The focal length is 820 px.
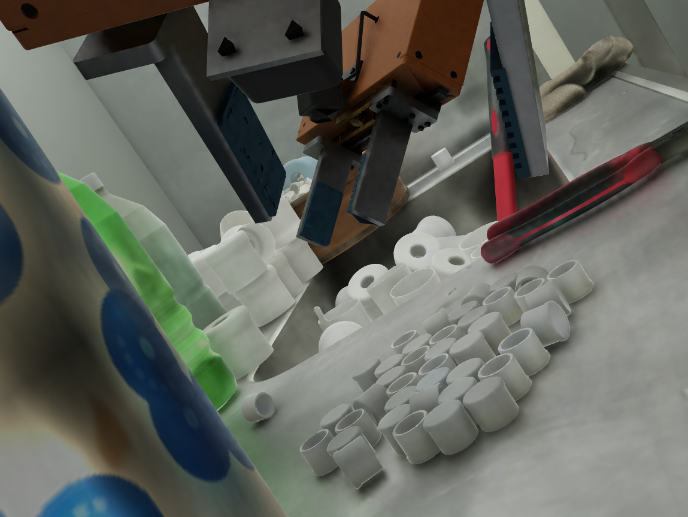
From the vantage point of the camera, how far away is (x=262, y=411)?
610 millimetres

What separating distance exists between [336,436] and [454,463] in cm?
8.6

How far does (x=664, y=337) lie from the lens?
34.6 centimetres

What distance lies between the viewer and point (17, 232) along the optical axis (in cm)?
24.1

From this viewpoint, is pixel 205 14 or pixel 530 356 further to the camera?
pixel 205 14

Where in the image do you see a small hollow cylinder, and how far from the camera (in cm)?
(259, 401), 61.2 cm

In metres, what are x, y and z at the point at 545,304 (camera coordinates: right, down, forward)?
(0.100, 0.023, 0.405)

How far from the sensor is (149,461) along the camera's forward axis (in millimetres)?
244

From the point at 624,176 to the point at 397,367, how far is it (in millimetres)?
217

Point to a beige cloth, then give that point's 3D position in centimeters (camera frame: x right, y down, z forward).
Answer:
[561, 86], at (27.3, -21.6, 102.5)

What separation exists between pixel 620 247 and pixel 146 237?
1.756ft

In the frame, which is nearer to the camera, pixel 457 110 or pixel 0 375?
pixel 0 375

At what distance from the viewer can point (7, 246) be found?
9.26 inches

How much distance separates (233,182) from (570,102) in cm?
83.7

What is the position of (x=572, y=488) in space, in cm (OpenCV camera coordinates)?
(8.1, 8.1, 28.8)

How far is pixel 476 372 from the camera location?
394 mm

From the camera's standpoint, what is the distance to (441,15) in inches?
20.16

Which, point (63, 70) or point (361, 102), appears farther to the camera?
point (63, 70)

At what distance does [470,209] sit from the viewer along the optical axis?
1.155 metres
